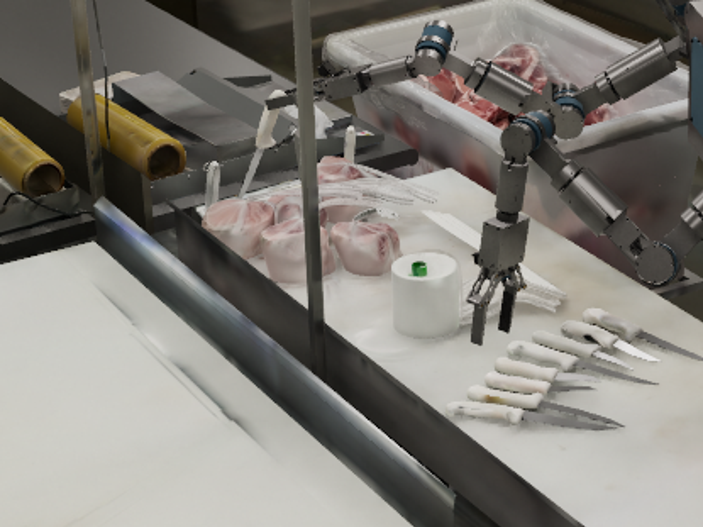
How wide is the white bag roll at (x=427, y=283), so I know how far to open the claw? I need it in m.
=> 0.13 m
Give the depth of the upright metal pole at (x=305, y=153) relative to the camera. I need it in m.
=> 4.27 m
